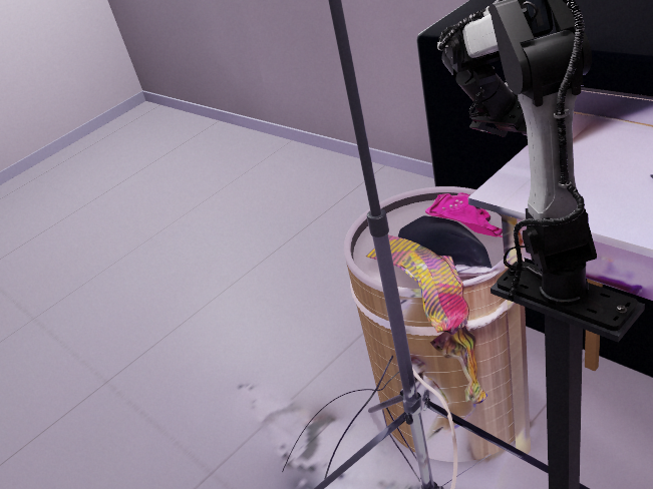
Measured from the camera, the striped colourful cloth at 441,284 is 4.7 feet away.
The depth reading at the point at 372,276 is 5.1 feet.
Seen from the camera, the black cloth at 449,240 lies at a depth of 4.9 feet.
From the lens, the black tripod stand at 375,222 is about 3.9 feet away.
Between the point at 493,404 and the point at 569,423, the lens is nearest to the point at 569,423.
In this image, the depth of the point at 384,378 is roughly 5.6 feet.
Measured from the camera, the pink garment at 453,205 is 5.2 feet away.
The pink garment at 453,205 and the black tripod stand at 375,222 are 1.5 feet apart.
